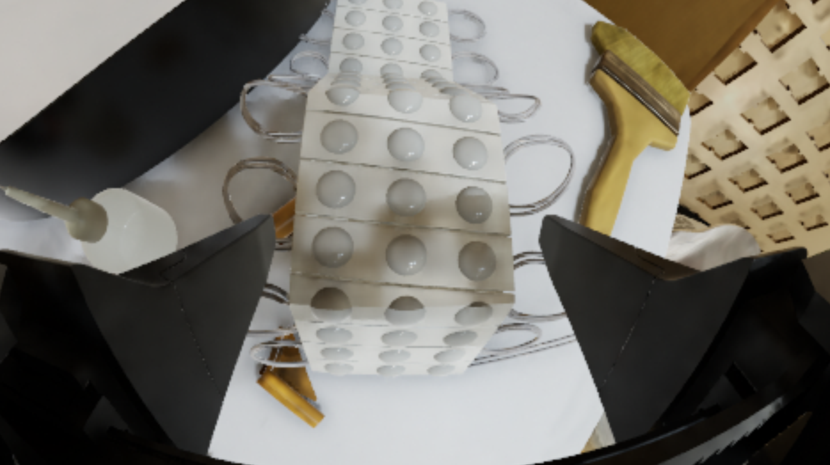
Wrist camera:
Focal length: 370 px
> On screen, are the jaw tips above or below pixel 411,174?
below
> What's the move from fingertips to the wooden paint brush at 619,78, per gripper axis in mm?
right by 165, up by 45, forward by 141
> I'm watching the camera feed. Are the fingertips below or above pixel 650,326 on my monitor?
above
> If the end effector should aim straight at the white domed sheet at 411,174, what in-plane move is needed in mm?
right by 1, up by 10
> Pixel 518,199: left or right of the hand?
right
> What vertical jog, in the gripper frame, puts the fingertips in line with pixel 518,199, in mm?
down by 29
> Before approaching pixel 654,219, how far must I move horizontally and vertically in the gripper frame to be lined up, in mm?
right by 185, down by 46
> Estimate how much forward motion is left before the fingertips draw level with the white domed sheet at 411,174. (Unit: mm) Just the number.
25
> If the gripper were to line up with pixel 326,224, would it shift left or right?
left
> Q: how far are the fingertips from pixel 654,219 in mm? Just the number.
212
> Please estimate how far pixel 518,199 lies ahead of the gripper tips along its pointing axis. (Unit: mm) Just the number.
89
